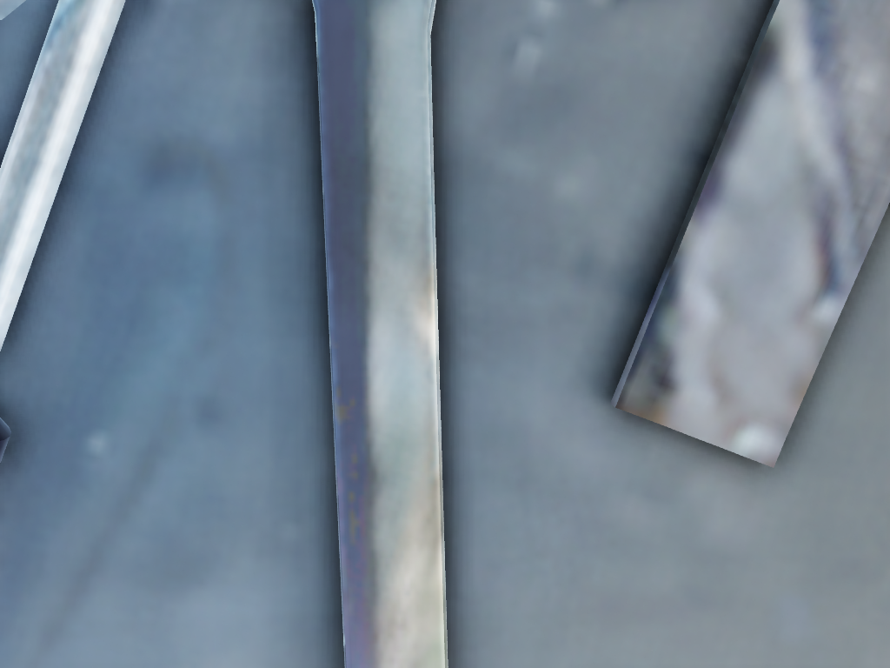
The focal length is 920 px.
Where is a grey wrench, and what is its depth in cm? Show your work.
Position in the image: (381, 464)
Edges: (329, 334), (438, 332)
Span in the image = sqrt((438 - 329)^2 + (334 - 332)^2) = 109 px
Real span ≈ 1.4 cm
Depth = focal length * real span / span in the image = 920 * 1.4 / 109 = 11.8 cm
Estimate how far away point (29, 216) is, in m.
0.110
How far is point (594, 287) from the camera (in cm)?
12.1
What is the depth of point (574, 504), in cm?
12.2
